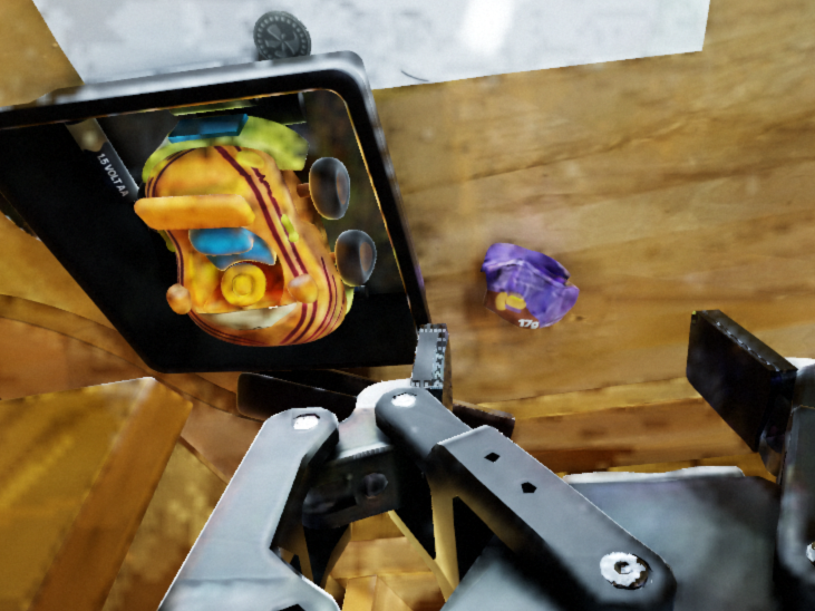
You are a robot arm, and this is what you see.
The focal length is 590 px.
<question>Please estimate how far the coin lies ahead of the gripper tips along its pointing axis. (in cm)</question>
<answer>12.8 cm</answer>
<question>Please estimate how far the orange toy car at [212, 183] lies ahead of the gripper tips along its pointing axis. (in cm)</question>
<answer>9.1 cm</answer>
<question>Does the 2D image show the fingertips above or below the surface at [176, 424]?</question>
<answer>above</answer>
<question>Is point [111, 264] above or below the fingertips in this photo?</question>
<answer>above</answer>
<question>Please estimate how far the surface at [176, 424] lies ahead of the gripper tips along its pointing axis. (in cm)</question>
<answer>0.6 cm</answer>
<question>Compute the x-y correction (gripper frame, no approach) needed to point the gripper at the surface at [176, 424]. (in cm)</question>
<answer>left: 11.7 cm, then down: 2.9 cm</answer>
